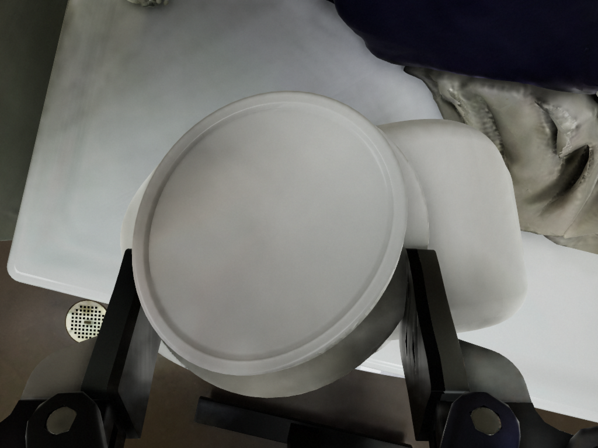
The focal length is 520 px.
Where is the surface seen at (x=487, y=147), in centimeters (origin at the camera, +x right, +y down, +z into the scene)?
(6.1, -2.5, 16.7)

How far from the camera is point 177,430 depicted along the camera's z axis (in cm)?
153.2

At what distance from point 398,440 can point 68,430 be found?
1601 millimetres

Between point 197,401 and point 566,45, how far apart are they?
1443 millimetres

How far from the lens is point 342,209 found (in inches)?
3.81

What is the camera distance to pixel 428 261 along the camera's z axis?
0.389 ft

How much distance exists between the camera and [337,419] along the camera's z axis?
153.1 centimetres

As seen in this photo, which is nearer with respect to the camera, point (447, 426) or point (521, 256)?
point (447, 426)

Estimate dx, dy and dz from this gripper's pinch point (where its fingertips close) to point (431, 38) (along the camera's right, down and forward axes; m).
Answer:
(0.091, -0.130, 0.202)

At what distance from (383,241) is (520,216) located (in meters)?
0.324

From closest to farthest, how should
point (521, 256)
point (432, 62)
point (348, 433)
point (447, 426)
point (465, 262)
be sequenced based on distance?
point (447, 426)
point (465, 262)
point (521, 256)
point (432, 62)
point (348, 433)

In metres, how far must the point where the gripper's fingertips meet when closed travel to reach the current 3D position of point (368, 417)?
1.522

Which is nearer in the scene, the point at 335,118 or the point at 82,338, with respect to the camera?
the point at 335,118

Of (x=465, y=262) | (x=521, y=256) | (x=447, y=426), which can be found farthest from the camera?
(x=521, y=256)

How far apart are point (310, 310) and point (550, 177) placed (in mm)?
332

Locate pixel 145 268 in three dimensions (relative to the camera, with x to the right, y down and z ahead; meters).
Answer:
(-0.028, 0.008, 0.094)

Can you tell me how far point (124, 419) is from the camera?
10.3 centimetres

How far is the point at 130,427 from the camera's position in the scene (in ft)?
0.346

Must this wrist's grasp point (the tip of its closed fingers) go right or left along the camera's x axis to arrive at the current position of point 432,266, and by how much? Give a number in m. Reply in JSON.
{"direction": "right", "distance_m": 0.035}

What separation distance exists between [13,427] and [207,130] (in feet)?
0.209

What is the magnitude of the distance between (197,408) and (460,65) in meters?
1.333

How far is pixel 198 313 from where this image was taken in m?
0.095

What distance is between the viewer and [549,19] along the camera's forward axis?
0.315 metres

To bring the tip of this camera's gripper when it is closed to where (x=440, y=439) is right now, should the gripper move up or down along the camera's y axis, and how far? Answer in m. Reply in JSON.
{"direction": "down", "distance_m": 0.029}

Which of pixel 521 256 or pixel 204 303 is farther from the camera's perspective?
pixel 521 256

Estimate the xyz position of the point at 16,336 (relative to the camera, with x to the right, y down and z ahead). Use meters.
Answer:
(-0.836, 0.332, 1.532)

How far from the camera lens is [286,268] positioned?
9.7cm
